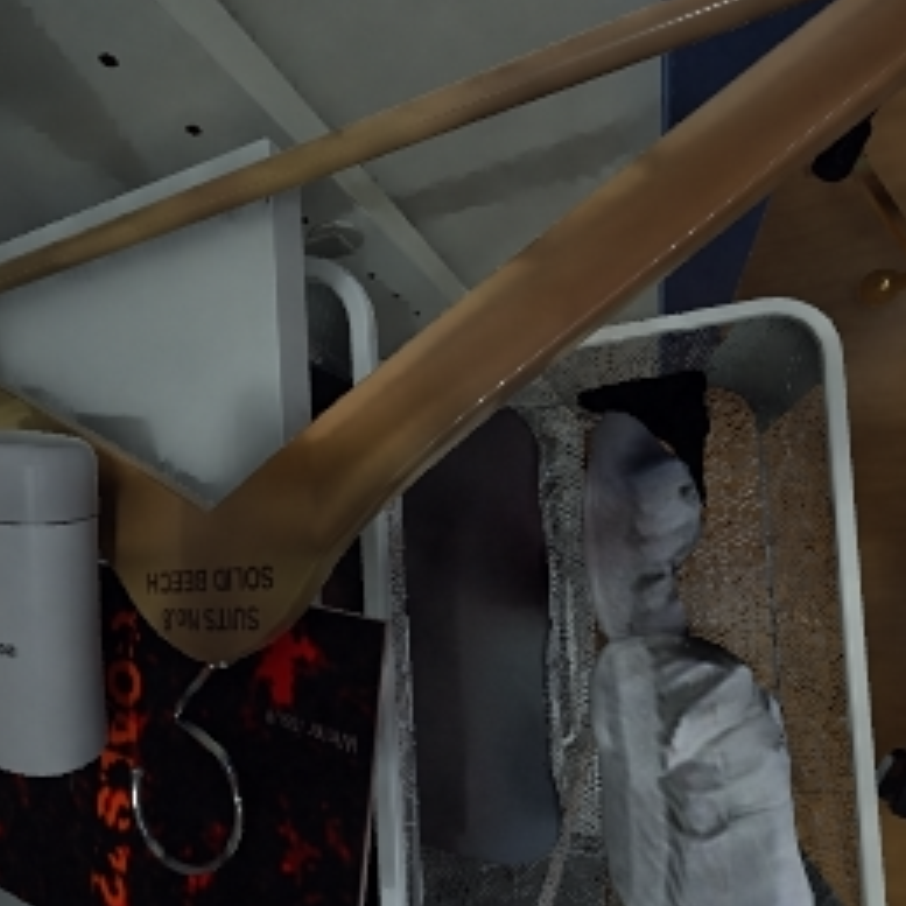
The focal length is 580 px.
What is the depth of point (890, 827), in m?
0.821
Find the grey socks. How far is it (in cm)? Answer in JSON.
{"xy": [631, 561], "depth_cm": 42.6}
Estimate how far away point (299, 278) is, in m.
0.204
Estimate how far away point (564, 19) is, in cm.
19.5
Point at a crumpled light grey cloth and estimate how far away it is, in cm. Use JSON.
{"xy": [666, 806], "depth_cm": 40.0}
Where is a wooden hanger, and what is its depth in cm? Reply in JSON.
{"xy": [362, 456], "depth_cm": 15.8}
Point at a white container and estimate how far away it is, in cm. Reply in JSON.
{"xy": [8, 592], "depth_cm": 17.3}
